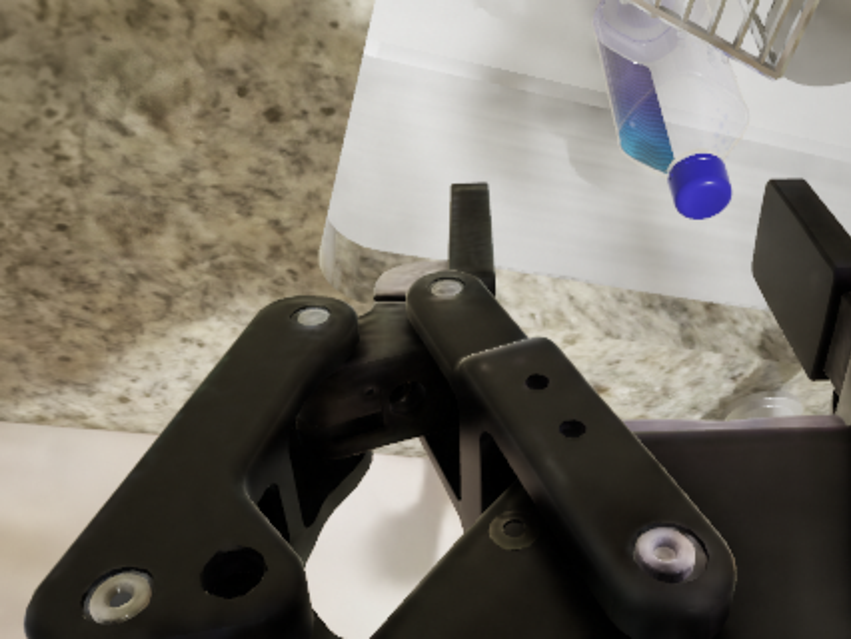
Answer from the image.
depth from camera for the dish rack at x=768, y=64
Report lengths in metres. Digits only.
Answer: 0.377
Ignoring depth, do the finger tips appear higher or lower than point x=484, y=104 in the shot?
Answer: Lower.
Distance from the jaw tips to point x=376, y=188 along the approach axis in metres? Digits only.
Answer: 0.307
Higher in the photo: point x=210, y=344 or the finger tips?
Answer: The finger tips.
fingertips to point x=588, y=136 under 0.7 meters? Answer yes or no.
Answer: Yes.
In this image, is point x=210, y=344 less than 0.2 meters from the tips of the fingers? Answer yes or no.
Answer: No.
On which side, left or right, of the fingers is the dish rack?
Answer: right
